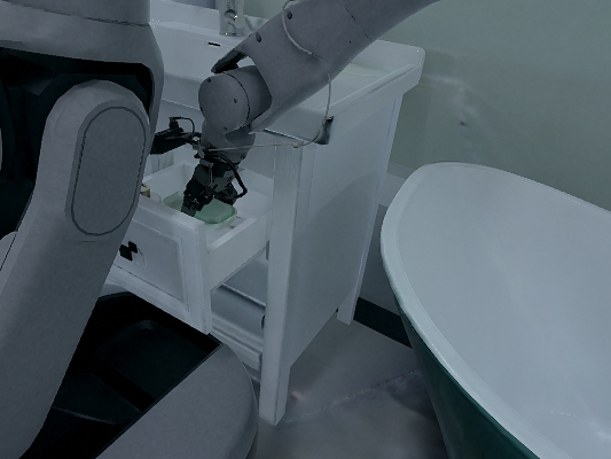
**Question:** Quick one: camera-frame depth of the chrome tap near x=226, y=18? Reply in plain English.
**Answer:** It's roughly 1139 mm from the lens.

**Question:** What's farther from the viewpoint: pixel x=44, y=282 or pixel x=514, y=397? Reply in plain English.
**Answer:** It's pixel x=514, y=397.

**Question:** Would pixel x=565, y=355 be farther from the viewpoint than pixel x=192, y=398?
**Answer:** yes

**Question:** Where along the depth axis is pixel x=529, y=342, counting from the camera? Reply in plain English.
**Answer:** Estimated at 1028 mm.

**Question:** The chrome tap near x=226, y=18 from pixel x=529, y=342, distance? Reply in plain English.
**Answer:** I'd say 1087 mm.

